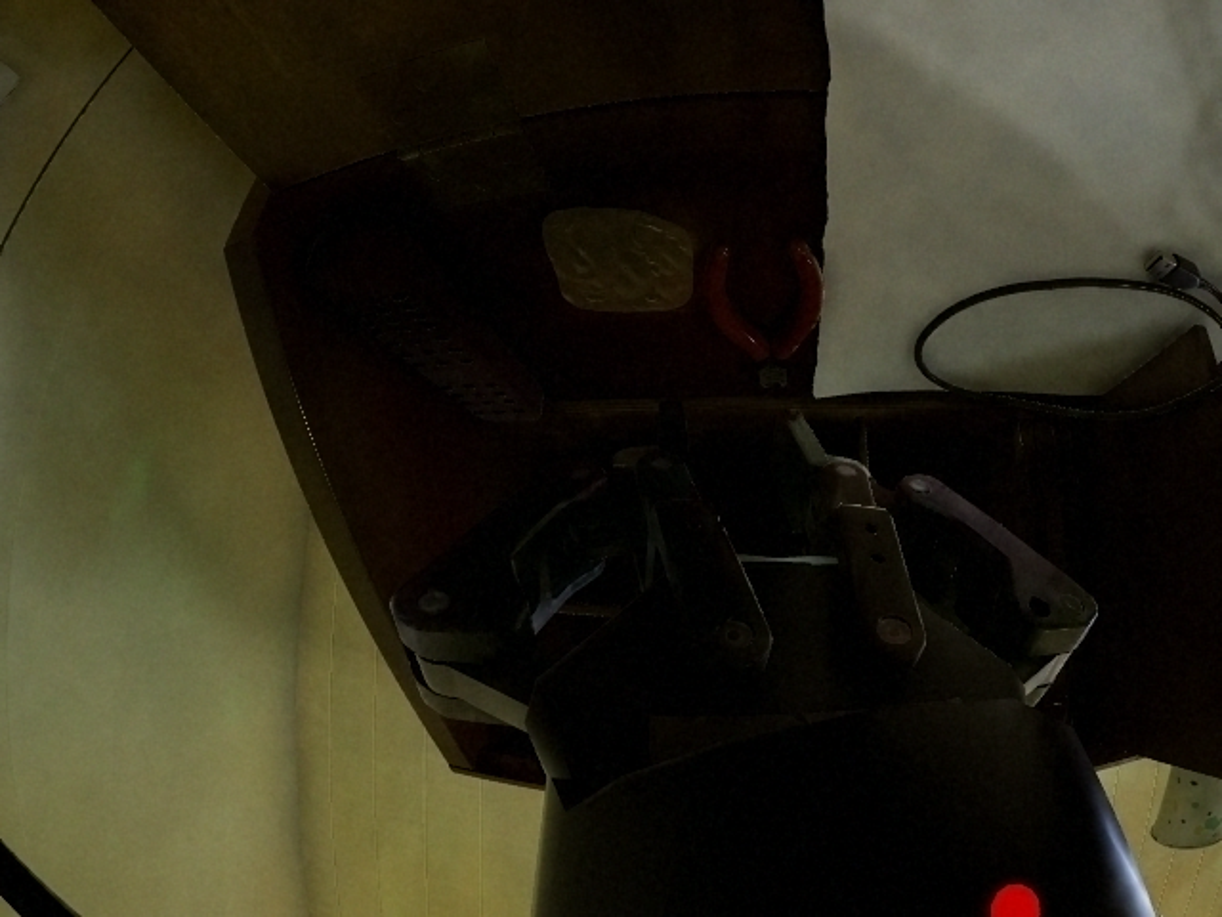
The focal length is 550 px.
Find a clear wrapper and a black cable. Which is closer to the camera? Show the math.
Clear wrapper: pixel (613, 241), depth: about 18.5 cm
Black cable: pixel (1182, 268), depth: about 12.1 cm
Comparison: 12.1 < 18.5
Closer: black cable
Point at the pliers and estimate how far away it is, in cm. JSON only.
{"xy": [797, 245], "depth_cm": 17.2}
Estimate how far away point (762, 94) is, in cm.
12.0
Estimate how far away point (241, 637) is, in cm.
58.2
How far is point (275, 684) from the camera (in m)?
0.630
